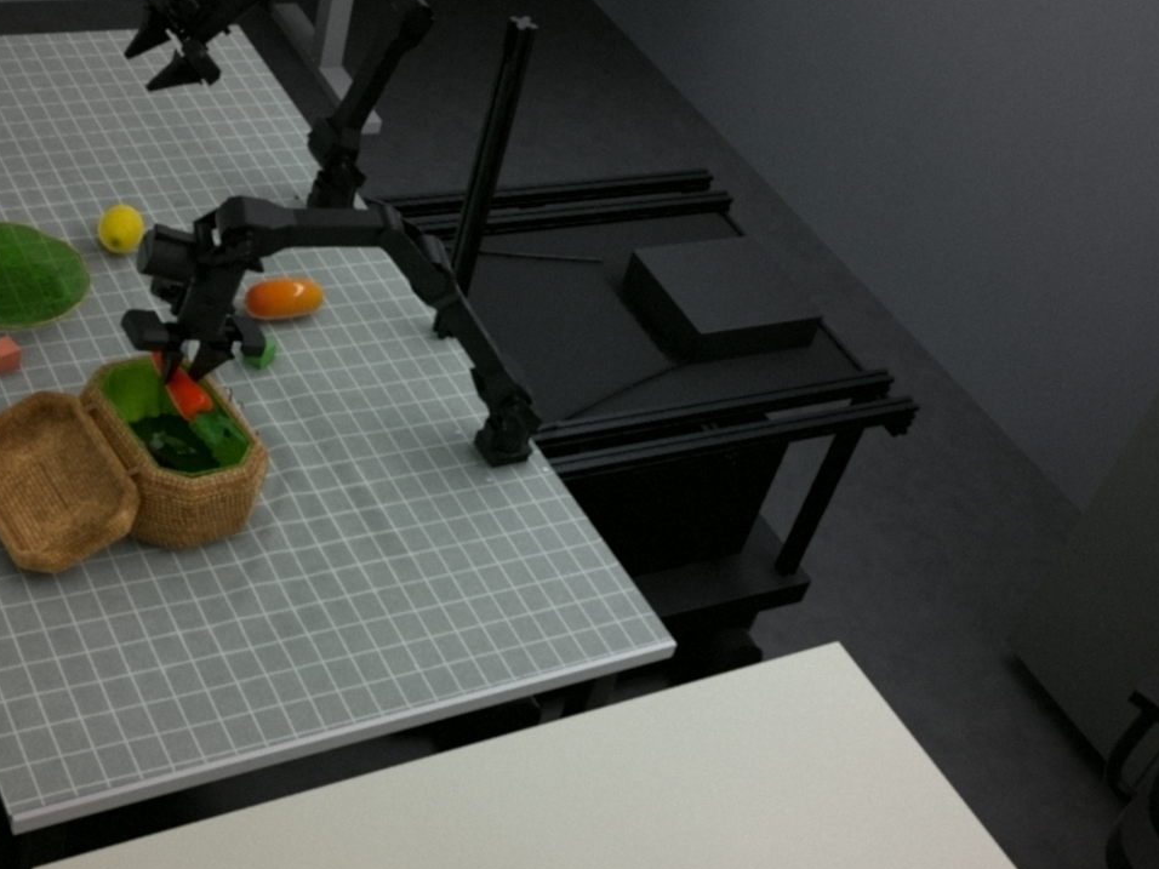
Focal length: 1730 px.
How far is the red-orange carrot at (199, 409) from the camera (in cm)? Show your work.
Real size: about 11.7 cm
Edges: (171, 380), (230, 442)
Size in pixels = sqrt((230 - 171)^2 + (442 - 380)^2) = 86 px
Distance = focal length * real size / size in pixels = 1730 * 11.7 / 86 = 235.4 cm
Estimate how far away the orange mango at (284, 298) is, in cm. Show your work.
Real size: about 12.1 cm
Edges: (243, 298), (323, 298)
Size in pixels = 323 - 243 = 80 px
Distance = focal length * real size / size in pixels = 1730 * 12.1 / 80 = 261.7 cm
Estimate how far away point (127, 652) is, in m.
2.101
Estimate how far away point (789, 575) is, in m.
3.245
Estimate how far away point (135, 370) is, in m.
2.327
